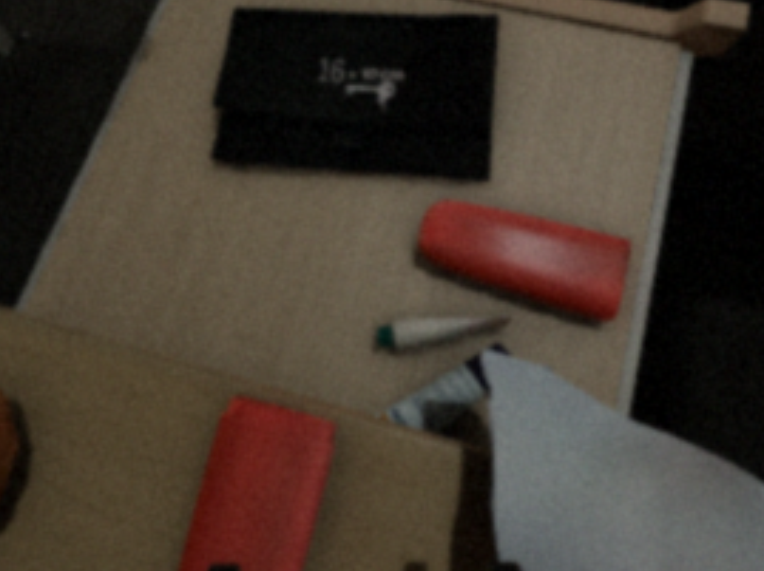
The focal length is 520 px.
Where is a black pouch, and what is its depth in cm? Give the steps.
Pixel: (276, 100)
Edges: (216, 83), (493, 98)
Apparent size = √((493 − 216)² + (98 − 83)²) = 277 px
True size ≈ 16.5 cm
Depth = focal length × true size / apparent size = 520 × 16.5 / 277 = 31.0 cm
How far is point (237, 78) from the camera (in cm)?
31.6
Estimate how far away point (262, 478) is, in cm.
18.4
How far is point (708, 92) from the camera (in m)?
1.040
